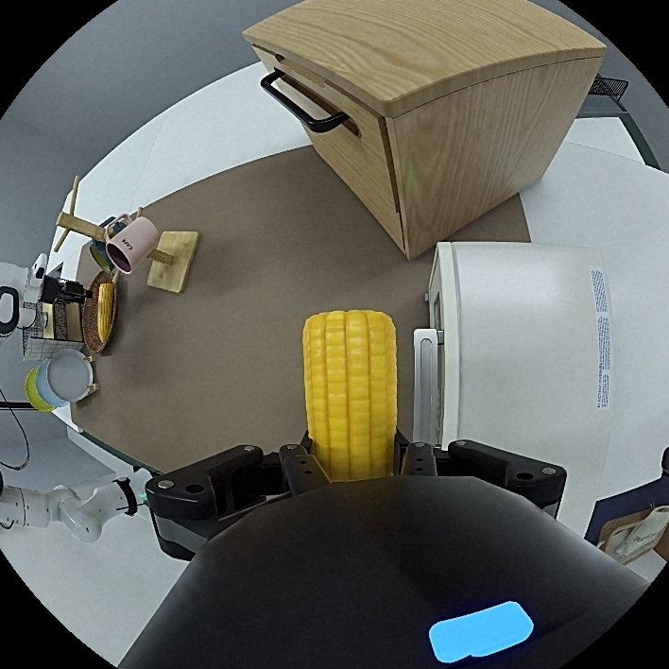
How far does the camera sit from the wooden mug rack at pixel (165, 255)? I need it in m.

That's 0.566 m.

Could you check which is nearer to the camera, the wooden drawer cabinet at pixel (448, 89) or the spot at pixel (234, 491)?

The spot at pixel (234, 491) is closer.

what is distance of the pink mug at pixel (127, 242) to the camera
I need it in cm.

39.4 cm.

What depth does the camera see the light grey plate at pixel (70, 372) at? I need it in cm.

I'd estimate 62.7 cm.

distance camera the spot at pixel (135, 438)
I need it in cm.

The camera is 61.3 cm from the spot at pixel (135, 438).

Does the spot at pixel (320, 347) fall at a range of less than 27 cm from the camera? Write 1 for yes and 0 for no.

1

